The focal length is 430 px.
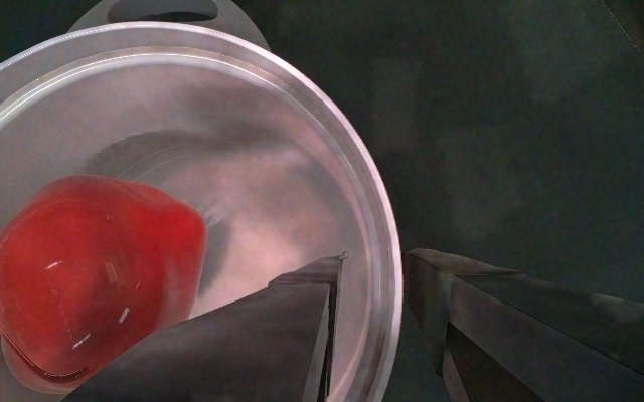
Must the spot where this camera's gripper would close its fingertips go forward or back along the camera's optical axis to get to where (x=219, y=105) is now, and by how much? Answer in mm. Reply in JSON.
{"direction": "forward", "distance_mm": 20}

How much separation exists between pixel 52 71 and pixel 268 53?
0.06 m

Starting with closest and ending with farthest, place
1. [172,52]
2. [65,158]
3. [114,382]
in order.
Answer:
1. [114,382]
2. [172,52]
3. [65,158]

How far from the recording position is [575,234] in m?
0.14

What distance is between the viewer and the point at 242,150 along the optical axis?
148mm

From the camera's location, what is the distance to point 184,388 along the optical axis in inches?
1.46

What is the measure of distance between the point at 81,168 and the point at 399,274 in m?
0.11

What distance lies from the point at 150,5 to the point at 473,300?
10.8cm

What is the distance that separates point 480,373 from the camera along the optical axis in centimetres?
7.9

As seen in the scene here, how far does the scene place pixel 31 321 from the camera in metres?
0.09

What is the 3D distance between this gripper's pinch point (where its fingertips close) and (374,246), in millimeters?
18

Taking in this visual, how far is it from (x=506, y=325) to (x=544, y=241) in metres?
0.09

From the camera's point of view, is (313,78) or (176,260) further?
(313,78)

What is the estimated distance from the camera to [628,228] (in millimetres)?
138

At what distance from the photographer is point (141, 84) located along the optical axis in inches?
4.52

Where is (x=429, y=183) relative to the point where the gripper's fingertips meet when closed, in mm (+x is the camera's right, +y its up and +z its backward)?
(23, 22, -36)

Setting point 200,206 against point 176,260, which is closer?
point 176,260

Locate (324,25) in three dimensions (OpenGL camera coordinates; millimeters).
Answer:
(1, 65, -158)

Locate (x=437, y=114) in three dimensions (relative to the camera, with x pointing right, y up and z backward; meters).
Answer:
(0.040, 0.030, -0.149)

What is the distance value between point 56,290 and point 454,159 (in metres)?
0.12

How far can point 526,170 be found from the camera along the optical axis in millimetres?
144

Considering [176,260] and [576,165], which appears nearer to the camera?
[176,260]

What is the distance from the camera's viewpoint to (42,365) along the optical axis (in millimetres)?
90

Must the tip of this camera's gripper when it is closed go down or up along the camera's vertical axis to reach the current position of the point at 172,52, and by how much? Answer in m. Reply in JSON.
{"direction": "up", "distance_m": 0.051}

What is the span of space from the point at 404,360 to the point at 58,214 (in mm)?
104

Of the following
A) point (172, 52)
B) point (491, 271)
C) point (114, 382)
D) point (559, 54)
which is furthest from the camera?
point (559, 54)

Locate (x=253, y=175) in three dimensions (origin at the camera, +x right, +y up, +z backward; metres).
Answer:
(-0.023, 0.009, -0.146)
